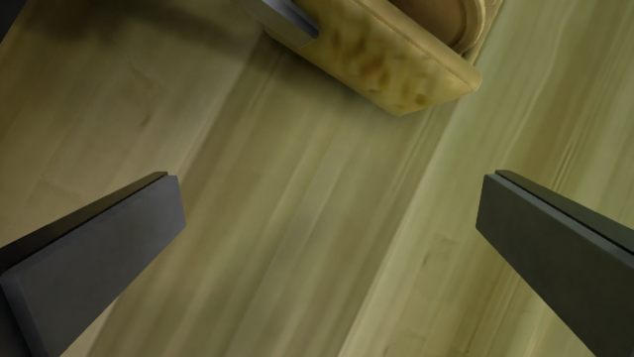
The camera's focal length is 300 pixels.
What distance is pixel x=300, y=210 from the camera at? ~18.8 cm
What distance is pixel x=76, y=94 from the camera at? ~15.4 cm
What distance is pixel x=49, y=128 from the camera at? ~15.1 cm
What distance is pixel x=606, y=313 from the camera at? ~4.7 cm
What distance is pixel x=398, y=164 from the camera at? ~20.5 cm
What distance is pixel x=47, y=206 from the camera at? ~15.3 cm
